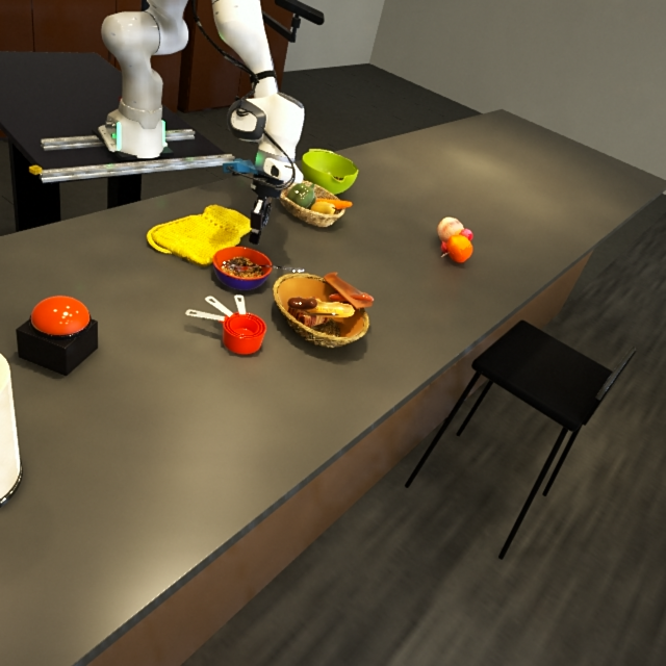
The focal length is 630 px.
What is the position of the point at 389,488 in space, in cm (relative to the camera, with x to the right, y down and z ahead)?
(20.6, 56.6, 229.1)

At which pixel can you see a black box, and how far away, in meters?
[49,335], 1.134 meters

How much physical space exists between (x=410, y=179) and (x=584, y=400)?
0.993m

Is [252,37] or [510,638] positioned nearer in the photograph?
[252,37]

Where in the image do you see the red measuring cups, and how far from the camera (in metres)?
(239,329), 1.367 metres

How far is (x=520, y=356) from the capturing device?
2.018m

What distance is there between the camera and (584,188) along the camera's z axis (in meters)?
2.677

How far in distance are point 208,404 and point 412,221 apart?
1098 millimetres

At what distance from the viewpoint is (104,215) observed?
1.644m

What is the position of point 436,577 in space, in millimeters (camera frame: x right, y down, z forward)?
(336, 791, 2042)

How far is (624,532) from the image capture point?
238.2 cm

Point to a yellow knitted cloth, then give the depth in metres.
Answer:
(230, 227), 1.690 metres

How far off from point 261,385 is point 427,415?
121.6 centimetres

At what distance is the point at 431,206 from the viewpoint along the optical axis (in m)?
2.168

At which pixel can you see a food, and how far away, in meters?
(307, 308), 1.411 meters

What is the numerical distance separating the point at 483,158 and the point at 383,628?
1.882m

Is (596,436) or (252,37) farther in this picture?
(596,436)

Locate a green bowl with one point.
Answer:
(324, 161)

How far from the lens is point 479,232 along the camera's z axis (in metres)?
2.088

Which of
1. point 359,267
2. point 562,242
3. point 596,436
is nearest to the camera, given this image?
point 359,267

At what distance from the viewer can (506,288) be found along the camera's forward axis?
1.824 meters

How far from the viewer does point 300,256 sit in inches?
67.14
